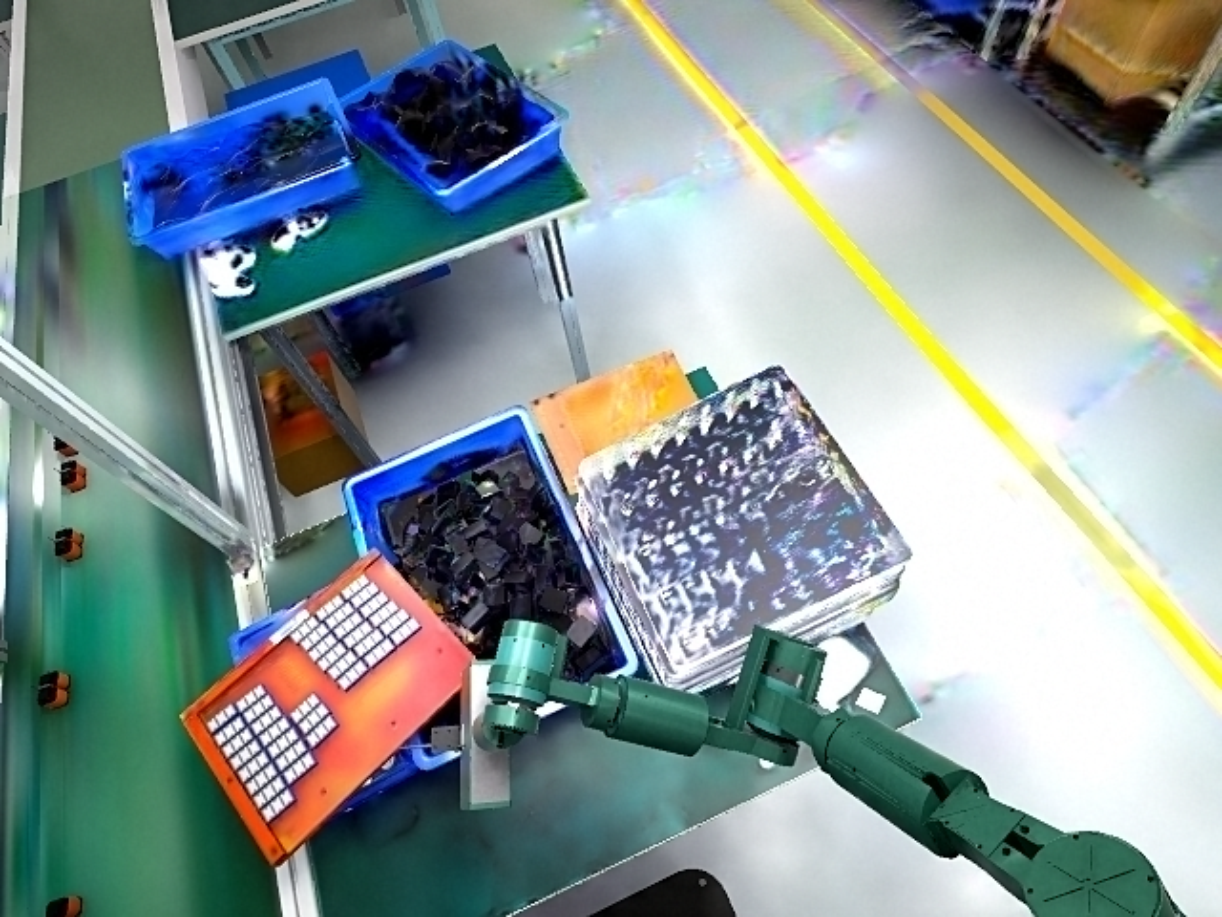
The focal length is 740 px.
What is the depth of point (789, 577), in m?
0.967
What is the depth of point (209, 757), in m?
0.993
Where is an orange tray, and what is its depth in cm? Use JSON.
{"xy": [380, 705], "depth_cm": 101.4}
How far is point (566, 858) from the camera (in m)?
1.033
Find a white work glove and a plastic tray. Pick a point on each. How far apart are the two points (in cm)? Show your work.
White work glove: pixel (214, 258), depth ≈ 171.8 cm
Plastic tray: pixel (772, 581), depth ≈ 96.7 cm
Difference across the image ≈ 129.7 cm
Depth difference = 171.8 - 96.7 = 75.1 cm
Straight-line distance = √(difference across the image² + depth difference²) = √(129.7² + 75.1²) = 149.9 cm
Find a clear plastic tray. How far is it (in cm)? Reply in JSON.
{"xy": [644, 616], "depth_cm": 97.4}
